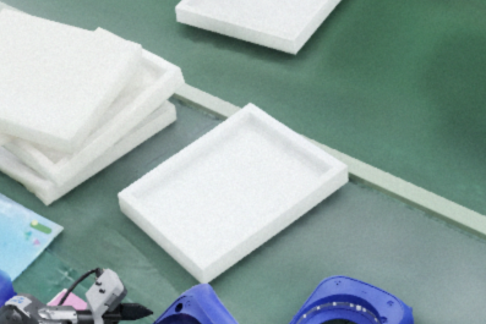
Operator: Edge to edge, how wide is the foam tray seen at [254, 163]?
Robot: 0.35 meters
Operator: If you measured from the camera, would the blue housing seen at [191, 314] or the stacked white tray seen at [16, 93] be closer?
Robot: the blue housing
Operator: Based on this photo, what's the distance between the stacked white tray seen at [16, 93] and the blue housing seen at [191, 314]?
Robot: 0.74 meters
